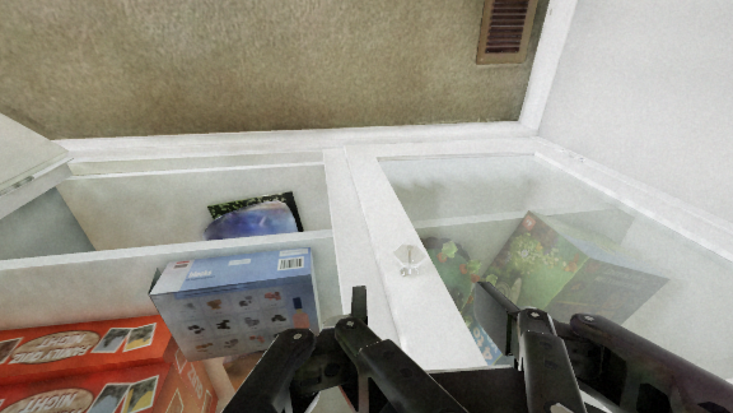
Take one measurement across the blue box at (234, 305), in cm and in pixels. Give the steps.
Physical size ≈ 15.0 cm
Edges: (227, 256), (241, 354)
Size in pixels = √((241 − 227)² + (354 − 256)²) = 99 px
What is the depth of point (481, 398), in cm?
8.1
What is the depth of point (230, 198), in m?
0.670
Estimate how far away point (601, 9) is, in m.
0.588
